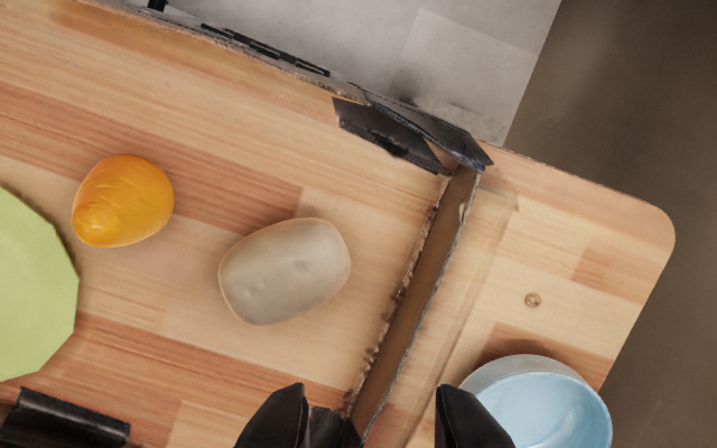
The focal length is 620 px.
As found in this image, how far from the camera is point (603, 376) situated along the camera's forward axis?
304mm

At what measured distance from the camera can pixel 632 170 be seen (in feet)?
1.598

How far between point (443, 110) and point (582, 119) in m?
0.223

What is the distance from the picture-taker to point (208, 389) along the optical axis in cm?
29.5

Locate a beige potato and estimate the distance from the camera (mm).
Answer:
[315,260], 240 mm

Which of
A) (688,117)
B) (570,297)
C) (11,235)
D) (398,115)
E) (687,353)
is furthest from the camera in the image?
(688,117)

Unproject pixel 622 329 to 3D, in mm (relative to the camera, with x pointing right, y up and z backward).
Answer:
(127, -51, -297)

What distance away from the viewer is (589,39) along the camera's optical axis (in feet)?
2.106

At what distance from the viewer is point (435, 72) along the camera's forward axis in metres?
0.777

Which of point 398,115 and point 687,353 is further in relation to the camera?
point 687,353

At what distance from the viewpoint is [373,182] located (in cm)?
27.1

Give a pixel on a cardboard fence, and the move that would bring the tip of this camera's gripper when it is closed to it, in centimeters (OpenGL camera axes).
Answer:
[371, 394], offset (0.1, -2.0, -9.5)

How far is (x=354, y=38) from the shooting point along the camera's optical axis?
76.1 cm

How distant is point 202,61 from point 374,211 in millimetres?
96

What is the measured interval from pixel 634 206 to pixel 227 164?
182mm

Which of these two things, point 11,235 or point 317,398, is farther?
point 317,398

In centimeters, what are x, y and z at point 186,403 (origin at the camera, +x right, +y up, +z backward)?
(-8.3, -8.6, -29.7)

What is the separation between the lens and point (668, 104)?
46.7 centimetres

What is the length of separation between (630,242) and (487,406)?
103 millimetres
